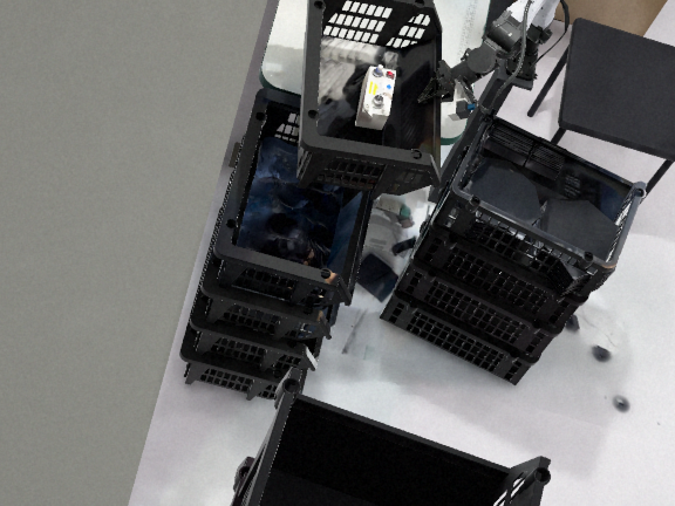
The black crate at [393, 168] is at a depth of 3.49 metres.
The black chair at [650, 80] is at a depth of 4.46 metres.
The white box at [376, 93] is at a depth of 3.64 metres.
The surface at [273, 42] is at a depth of 3.87 metres.
